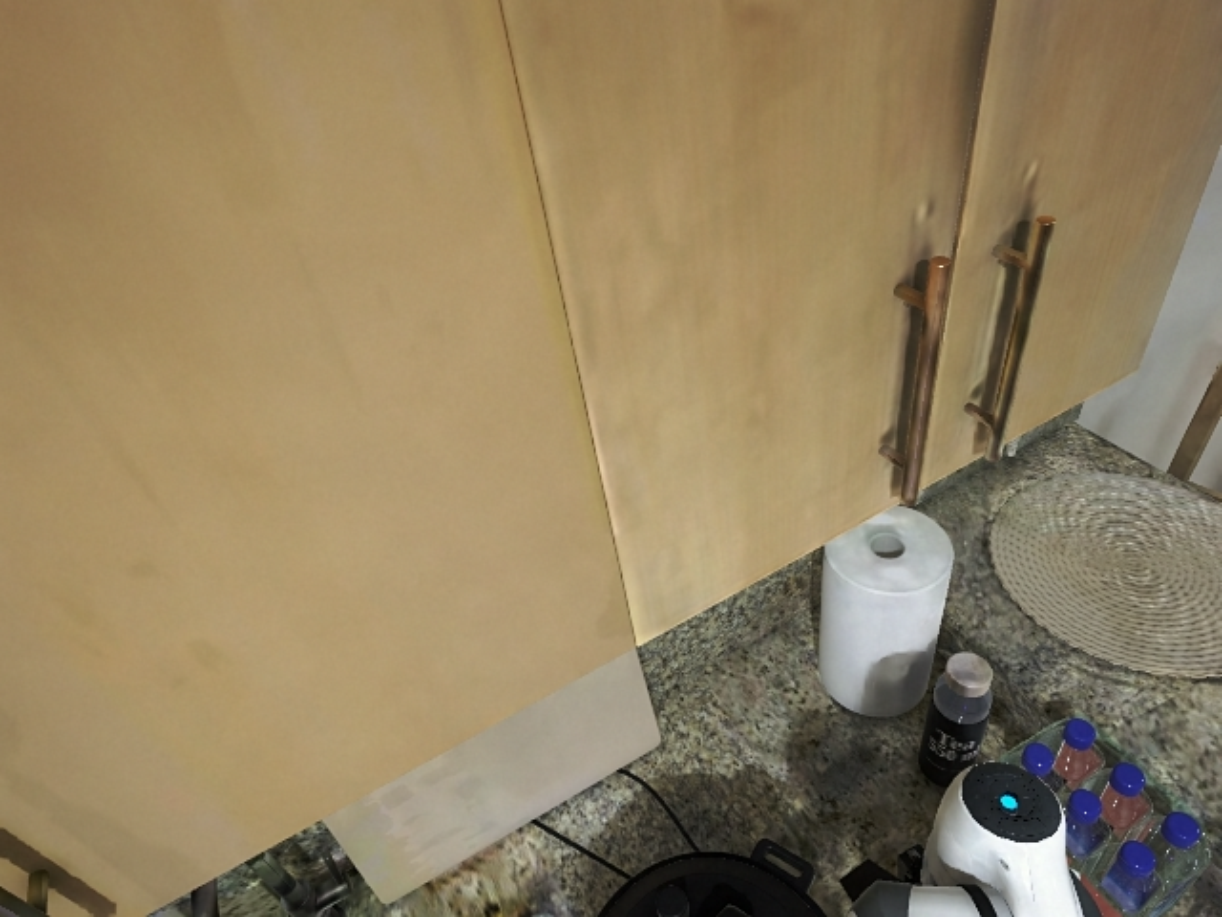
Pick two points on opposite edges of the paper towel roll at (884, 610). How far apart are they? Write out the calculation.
Real span ≈ 15.3 cm
Edges: (821, 598), (940, 622)
Apparent span = √((940 - 821)² + (622 - 598)²) = 121 px
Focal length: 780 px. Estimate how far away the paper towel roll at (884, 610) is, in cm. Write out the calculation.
Depth = focal length × real span / apparent span = 780 × 15.3 / 121 = 98.6 cm
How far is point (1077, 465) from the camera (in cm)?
128.8
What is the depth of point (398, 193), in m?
0.33
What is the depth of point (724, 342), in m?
0.46
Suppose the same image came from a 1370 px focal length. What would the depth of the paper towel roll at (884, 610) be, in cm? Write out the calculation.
Depth = focal length × real span / apparent span = 1370 × 15.3 / 121 = 173.2 cm
